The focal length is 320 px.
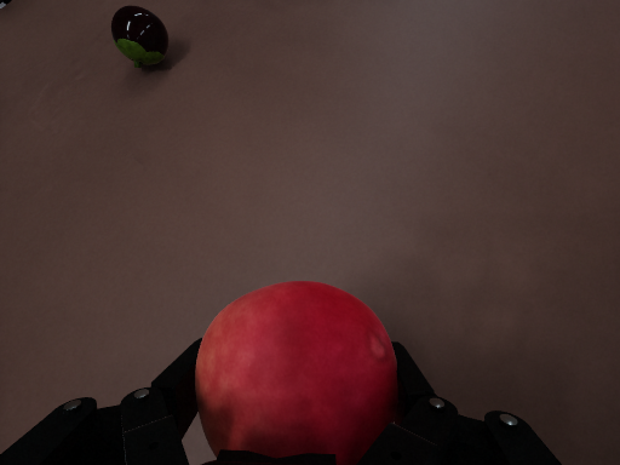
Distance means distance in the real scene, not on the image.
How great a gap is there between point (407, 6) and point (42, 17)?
533mm

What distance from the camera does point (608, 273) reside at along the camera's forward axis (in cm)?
23.6

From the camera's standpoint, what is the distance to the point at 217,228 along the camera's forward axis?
0.29m

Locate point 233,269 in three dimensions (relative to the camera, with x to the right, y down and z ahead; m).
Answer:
(-0.066, 0.032, 0.271)

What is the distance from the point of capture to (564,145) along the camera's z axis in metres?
0.29

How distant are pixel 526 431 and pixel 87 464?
129 millimetres

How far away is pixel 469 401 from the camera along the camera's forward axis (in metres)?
0.21

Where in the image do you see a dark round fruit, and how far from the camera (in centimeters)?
[149, 34], 35.5 centimeters

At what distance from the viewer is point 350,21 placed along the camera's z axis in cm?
39.4

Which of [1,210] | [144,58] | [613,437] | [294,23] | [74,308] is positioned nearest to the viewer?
[613,437]

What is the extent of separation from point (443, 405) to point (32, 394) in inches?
12.04

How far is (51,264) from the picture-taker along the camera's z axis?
29.3 centimetres

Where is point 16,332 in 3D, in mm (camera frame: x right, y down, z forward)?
(-250, 85, 269)

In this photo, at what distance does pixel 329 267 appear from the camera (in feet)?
0.86

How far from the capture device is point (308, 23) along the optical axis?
1.315 feet

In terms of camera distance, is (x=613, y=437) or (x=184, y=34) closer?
(x=613, y=437)

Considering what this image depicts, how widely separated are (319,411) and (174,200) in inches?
10.37

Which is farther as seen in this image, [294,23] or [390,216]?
[294,23]
